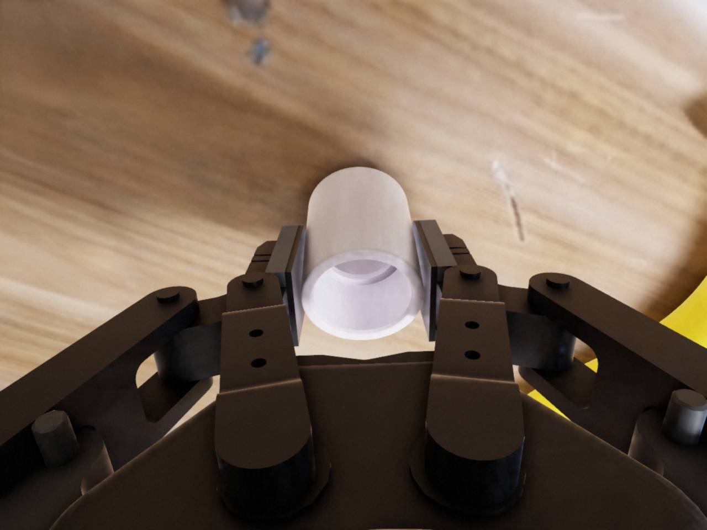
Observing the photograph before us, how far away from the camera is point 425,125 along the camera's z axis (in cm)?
16.0

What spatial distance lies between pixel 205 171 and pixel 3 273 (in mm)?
96

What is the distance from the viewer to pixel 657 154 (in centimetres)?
16.8

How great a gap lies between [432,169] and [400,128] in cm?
1.9

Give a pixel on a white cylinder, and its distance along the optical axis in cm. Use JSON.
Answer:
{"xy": [383, 296], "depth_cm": 15.4}

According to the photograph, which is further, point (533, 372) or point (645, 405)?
point (533, 372)

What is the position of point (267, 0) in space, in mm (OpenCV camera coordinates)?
(-24, -72, 136)

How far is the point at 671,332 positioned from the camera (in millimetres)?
92

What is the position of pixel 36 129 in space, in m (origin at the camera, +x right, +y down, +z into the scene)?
(-0.101, -0.043, 0.158)

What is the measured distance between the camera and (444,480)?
0.198 ft

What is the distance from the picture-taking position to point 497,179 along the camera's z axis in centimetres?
17.3

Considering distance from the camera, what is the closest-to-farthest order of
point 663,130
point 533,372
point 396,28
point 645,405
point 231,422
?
point 231,422
point 645,405
point 533,372
point 396,28
point 663,130

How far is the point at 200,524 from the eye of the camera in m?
0.06

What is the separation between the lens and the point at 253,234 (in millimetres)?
185

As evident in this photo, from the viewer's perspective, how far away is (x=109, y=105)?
154 millimetres

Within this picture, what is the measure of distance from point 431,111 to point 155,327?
10.5 cm

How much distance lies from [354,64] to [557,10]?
59 millimetres

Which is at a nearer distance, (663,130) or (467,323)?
(467,323)
